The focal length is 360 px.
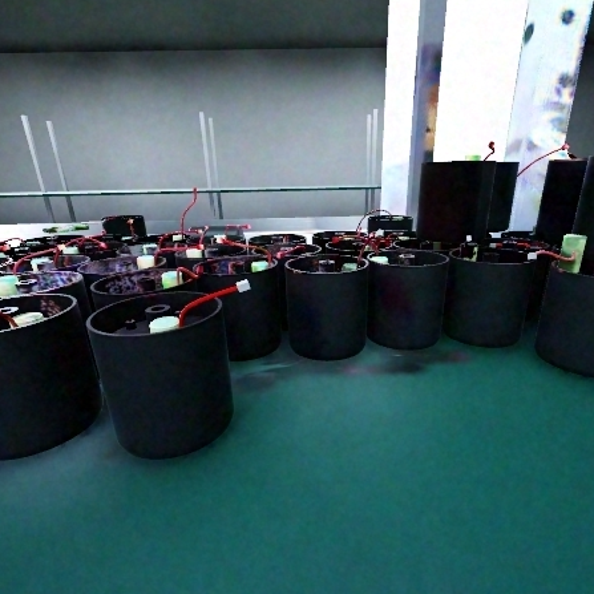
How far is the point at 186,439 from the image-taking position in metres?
0.21

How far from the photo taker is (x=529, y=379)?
0.28m

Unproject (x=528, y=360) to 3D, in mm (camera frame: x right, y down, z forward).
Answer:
(203, 57, 303)

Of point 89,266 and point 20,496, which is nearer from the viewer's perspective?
point 20,496

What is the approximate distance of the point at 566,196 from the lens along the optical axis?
358mm

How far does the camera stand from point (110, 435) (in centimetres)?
23.8

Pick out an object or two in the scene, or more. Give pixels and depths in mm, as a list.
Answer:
- black case (444, 202): 366 mm

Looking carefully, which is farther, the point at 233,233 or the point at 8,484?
the point at 233,233

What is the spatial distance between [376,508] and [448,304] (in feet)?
0.74

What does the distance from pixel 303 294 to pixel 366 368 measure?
83 millimetres

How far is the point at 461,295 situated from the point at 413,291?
0.05 meters

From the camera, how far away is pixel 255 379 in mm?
295

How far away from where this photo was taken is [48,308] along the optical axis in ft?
0.87

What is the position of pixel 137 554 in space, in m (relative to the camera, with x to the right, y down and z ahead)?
(-0.070, 0.115, 0.158)

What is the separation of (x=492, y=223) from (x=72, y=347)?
0.44 metres

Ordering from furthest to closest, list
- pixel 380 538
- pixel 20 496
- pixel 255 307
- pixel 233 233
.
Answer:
pixel 233 233, pixel 255 307, pixel 20 496, pixel 380 538

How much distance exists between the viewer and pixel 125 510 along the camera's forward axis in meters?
0.18

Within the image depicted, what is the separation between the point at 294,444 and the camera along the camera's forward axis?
219 millimetres
